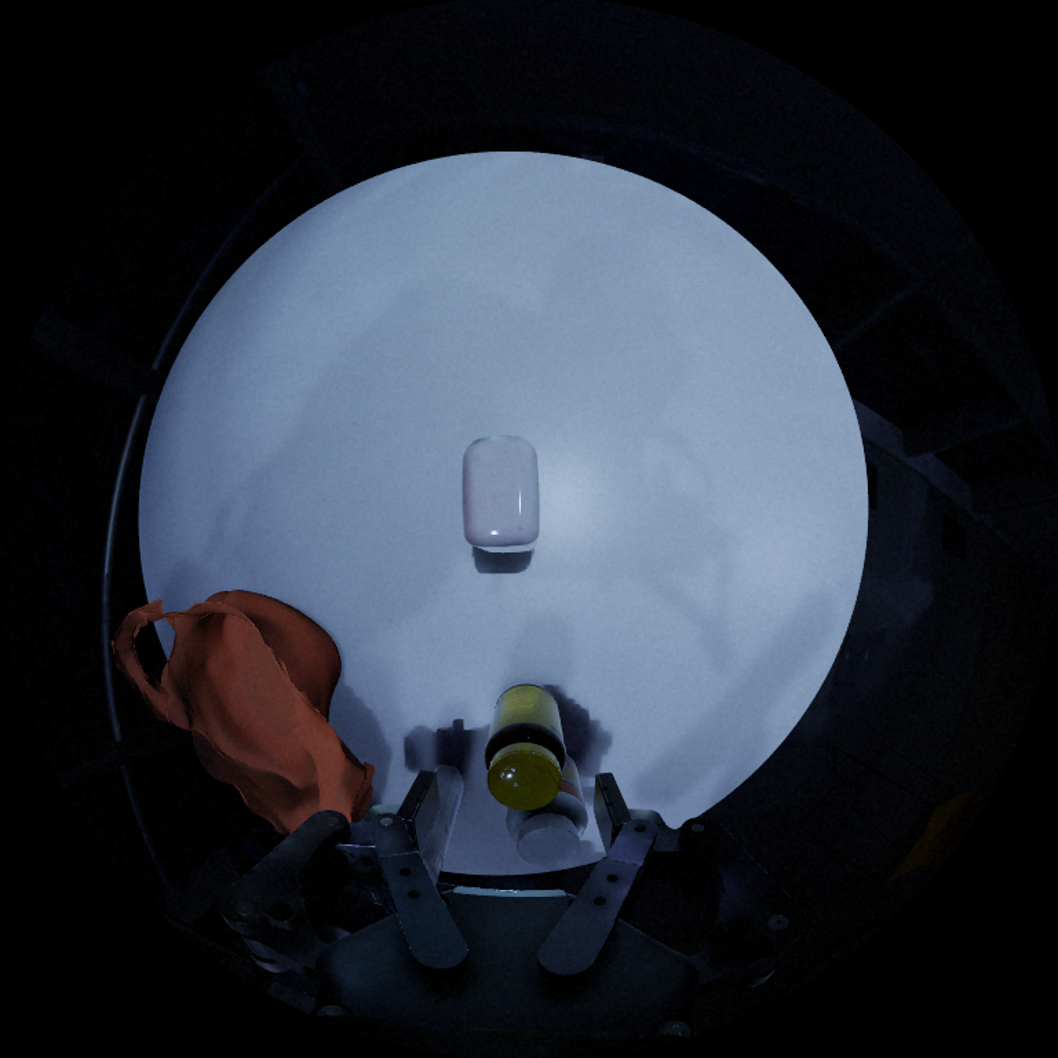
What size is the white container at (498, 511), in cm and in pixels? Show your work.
Actual size ~ 6.9 cm
Edges: (500, 435), (500, 552)
Size in pixels = 552 - 435 = 117 px
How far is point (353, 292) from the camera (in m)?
0.306
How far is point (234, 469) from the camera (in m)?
0.290
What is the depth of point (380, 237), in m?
0.314
